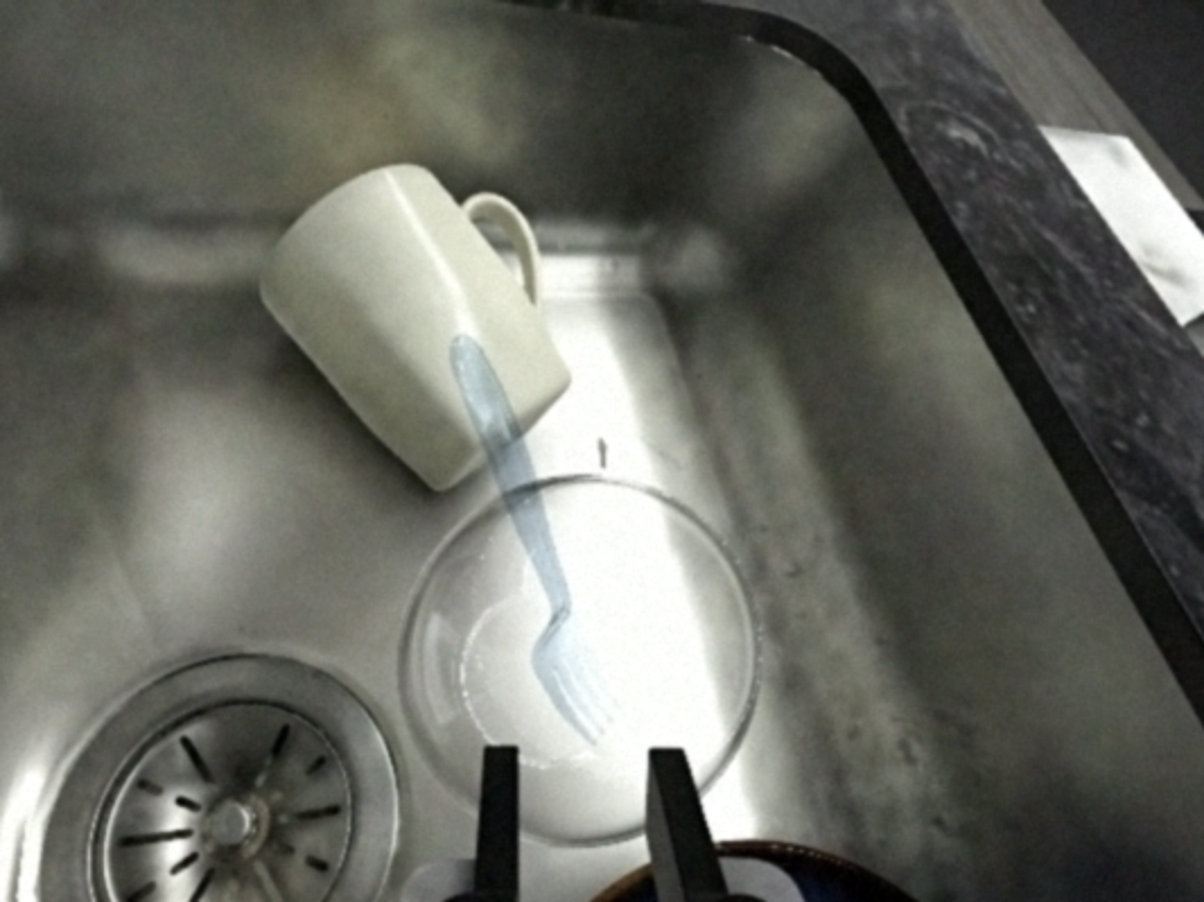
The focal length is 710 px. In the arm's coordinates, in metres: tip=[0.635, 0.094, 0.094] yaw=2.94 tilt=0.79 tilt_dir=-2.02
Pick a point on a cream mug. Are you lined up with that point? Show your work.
Cream mug: at (405, 306)
Going straight down, the gripper lands at: (516, 800)
Gap right in the picture: about -0.045 m
Gap up in the picture: about 0.163 m
Picture right, in the arm's axes = (cos(yaw), sin(yaw)) = (cos(2.94), sin(2.94)) = (-0.980, 0.200)
Picture up, in the arm's axes = (-sin(yaw), cos(yaw)) = (-0.200, -0.980)
Move = gap right * picture right + gap up * picture up = -0.045 * (-0.980, 0.200) + 0.163 * (-0.200, -0.980) = (0.011, -0.169) m
New position = tip + move = (0.635, 0.094) + (0.011, -0.169) = (0.646, -0.075) m
Distance to move = sqrt(0.011^2 + (-0.169)^2) = 0.169 m
Lined up (within 0.02 m)? 0.169 >= 0.02, so no
